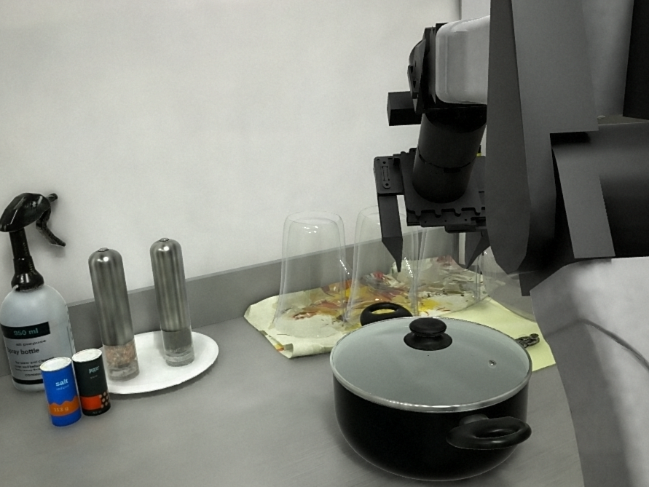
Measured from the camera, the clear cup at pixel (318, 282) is 1.026 meters away.
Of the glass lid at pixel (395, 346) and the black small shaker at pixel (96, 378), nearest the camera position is the glass lid.
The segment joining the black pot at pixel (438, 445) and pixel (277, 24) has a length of 0.818 meters.
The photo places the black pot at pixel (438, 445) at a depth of 0.633 meters.
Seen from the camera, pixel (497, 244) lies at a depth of 0.271 meters.
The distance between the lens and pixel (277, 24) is 1.111 meters.
